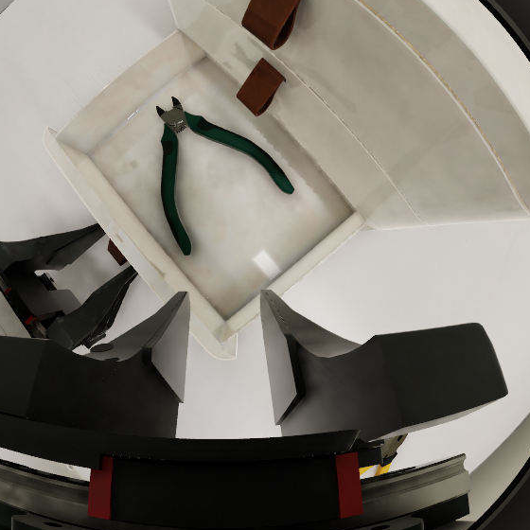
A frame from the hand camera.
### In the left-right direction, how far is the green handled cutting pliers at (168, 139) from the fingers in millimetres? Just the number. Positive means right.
-54

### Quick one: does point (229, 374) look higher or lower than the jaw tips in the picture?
lower

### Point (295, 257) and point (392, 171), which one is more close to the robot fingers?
point (392, 171)

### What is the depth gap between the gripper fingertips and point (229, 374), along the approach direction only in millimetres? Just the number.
28

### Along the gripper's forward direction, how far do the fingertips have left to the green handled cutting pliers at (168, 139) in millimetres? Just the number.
194

